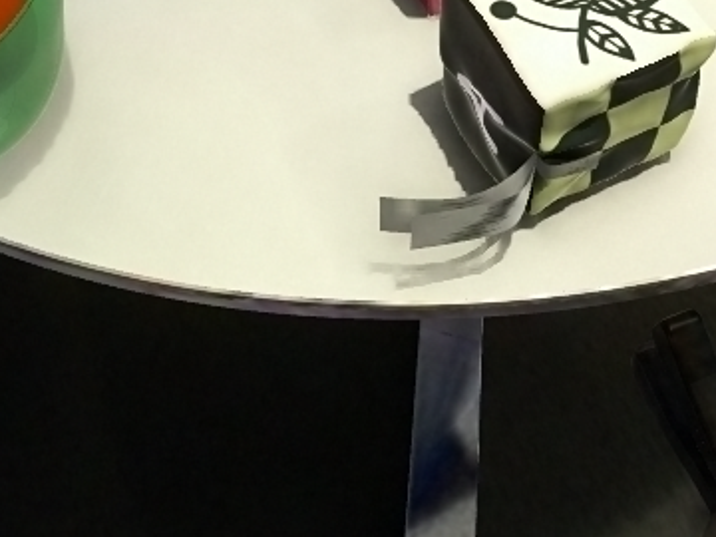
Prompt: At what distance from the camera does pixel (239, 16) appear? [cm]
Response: 44.7 cm

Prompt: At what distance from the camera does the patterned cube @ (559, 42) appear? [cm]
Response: 31.6 cm

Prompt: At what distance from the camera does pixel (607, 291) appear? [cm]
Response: 35.9 cm

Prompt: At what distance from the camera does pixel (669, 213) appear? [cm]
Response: 37.1 cm

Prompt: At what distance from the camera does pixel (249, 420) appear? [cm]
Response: 114.2 cm

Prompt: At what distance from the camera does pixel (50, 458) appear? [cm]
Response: 115.2 cm

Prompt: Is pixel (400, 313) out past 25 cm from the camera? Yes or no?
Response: yes

